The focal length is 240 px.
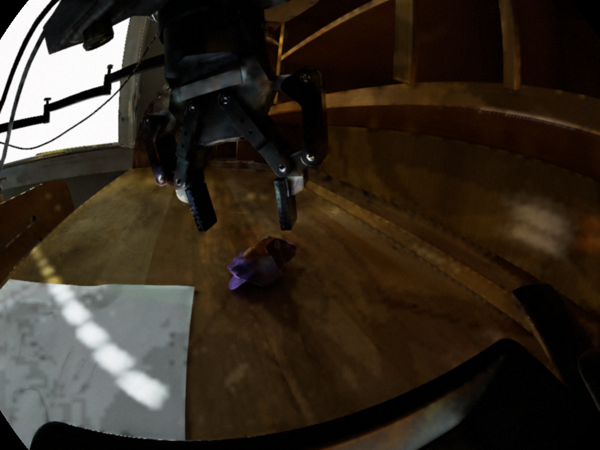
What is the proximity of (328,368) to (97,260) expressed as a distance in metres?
0.23

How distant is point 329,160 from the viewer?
1.851 feet

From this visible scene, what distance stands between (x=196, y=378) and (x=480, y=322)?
8.07 inches

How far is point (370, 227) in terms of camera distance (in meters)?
0.33

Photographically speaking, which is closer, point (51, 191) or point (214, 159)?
point (51, 191)

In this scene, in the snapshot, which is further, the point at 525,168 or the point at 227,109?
the point at 525,168

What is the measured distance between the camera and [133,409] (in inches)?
2.77

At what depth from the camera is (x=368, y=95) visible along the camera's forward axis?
0.545 feet

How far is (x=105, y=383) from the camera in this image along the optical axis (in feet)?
0.25

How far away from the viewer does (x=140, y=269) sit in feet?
0.60

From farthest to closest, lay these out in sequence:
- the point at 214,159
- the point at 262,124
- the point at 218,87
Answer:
the point at 214,159 → the point at 262,124 → the point at 218,87

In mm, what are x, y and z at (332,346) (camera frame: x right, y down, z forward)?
(20, 73, 133)

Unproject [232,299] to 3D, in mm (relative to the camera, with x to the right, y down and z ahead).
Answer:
(-49, 54, 166)

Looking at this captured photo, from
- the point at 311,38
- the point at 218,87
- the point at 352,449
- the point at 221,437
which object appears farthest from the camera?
the point at 311,38

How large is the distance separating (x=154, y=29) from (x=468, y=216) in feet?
3.50

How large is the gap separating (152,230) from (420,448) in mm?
314

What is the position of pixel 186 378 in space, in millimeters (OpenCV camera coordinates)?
(-59, 80, 99)

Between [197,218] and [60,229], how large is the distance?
0.26 meters

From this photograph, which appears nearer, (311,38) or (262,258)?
(262,258)

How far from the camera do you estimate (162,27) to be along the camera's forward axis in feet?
0.32

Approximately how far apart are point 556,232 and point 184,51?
349mm

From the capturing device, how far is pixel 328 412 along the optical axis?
92 mm

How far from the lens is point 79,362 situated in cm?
8.0
